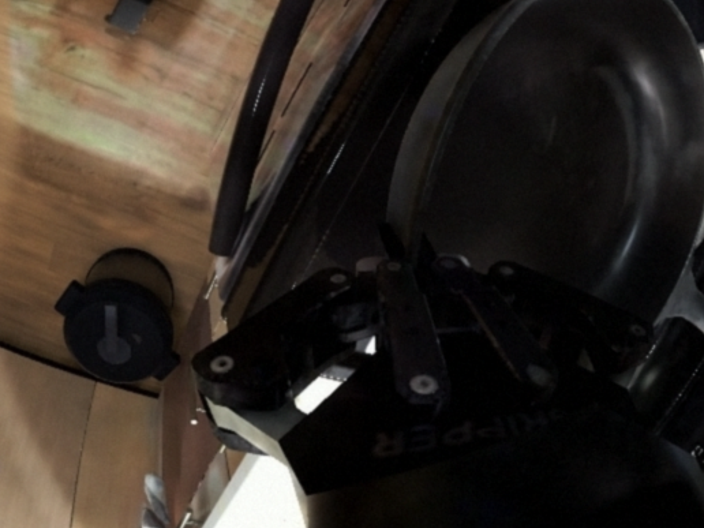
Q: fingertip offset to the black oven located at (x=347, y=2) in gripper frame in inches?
Left: 0.4 in, up: 5.2 in, forward: 7.8 in.
